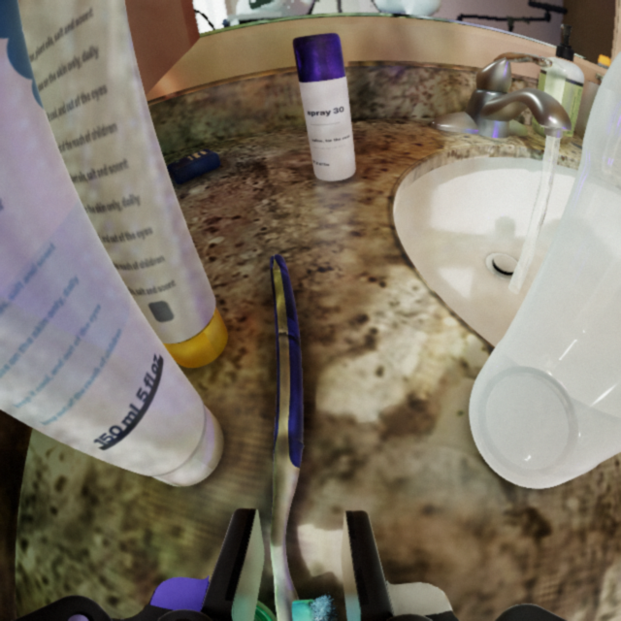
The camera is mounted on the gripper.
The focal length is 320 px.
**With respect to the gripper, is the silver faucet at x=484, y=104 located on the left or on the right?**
Right

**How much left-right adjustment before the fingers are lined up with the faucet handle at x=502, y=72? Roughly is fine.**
Right 22 centimeters

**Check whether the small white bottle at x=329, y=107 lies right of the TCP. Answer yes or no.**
Yes

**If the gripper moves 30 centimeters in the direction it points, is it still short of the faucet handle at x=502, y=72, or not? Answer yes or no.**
No

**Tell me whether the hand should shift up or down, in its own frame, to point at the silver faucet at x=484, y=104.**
Up

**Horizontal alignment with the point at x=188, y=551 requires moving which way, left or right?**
Left

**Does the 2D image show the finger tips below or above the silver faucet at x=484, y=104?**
Below

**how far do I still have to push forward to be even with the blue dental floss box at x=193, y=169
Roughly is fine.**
About 21 centimeters

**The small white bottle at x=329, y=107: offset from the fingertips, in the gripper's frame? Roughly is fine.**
Right 2 centimeters / up 20 centimeters / forward 13 centimeters

